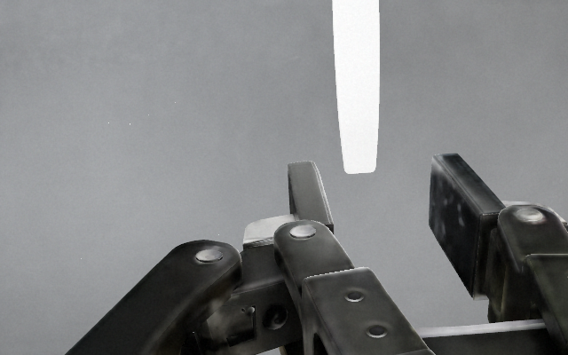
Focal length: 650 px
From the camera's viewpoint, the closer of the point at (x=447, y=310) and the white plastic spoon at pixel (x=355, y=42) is the white plastic spoon at pixel (x=355, y=42).
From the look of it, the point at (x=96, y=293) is 13.1 inches from the camera.
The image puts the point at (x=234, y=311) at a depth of 4.7 inches.
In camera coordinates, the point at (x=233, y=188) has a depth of 12.8 inches.
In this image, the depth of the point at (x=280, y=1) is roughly 12.1 inches.
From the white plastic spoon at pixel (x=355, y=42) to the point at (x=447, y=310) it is 8.2 inches.
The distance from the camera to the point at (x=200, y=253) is 4.7 inches.
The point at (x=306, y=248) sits 4.7 inches from the camera.
